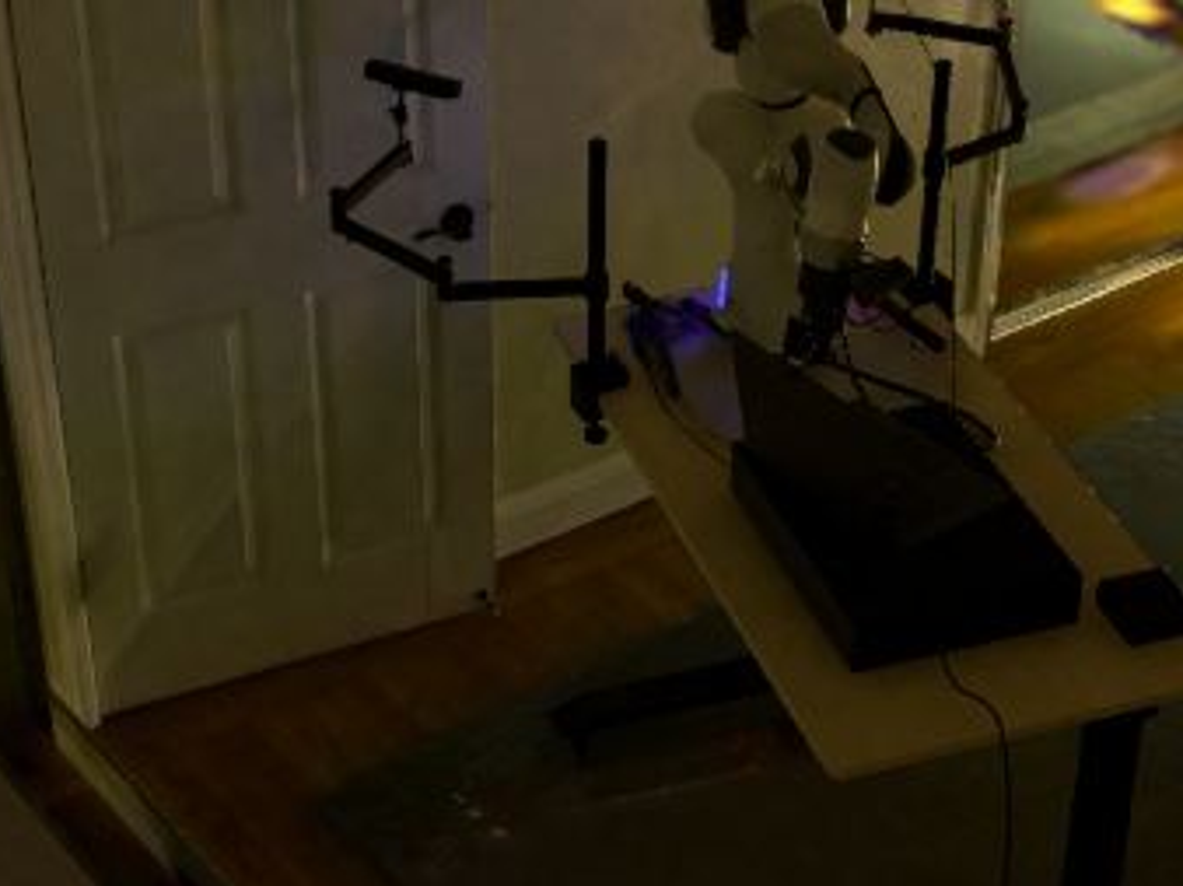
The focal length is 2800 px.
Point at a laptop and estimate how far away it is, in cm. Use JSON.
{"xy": [904, 502], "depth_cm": 408.2}
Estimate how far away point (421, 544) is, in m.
5.302
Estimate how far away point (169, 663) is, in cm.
518.2
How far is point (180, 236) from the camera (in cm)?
468.4
